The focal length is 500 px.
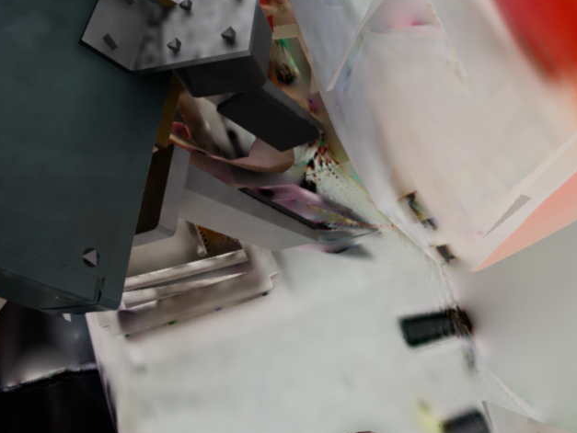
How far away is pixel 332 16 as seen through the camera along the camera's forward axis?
15.2 centimetres

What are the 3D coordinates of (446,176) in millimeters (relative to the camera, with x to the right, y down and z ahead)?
(44, -10, 135)

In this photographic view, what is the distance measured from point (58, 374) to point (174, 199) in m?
0.222

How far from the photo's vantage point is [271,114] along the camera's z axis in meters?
0.200

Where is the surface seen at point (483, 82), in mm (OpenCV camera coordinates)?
(44, -29, 104)

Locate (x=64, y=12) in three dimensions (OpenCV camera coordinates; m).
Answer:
(-0.059, -0.052, 0.114)

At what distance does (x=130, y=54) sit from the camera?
127mm

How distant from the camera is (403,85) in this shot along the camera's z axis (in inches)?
5.06

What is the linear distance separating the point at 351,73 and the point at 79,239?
0.100 m

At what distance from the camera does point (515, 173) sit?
109 millimetres

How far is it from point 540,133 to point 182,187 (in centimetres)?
9.5

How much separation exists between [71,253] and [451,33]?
101 mm

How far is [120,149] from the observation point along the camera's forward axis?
12.2 cm

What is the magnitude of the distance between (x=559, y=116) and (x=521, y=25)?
0.020 meters

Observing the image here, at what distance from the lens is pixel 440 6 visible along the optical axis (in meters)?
0.105

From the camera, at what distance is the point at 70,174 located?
4.32 inches

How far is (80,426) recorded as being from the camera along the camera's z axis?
10.95 inches
